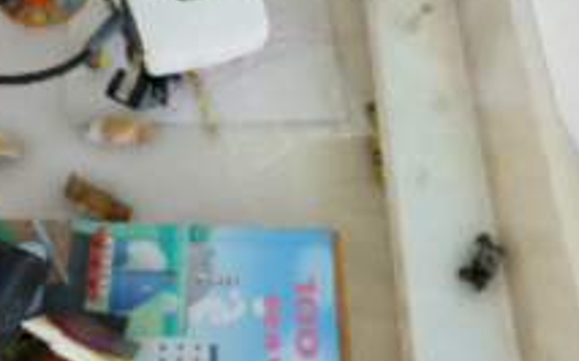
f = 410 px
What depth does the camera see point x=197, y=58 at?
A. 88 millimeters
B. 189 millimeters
B
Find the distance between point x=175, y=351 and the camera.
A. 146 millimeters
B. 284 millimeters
B
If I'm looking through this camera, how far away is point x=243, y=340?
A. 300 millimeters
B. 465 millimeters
A
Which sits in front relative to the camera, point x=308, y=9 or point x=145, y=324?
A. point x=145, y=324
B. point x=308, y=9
A
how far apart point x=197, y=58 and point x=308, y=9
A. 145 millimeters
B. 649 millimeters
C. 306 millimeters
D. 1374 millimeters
C
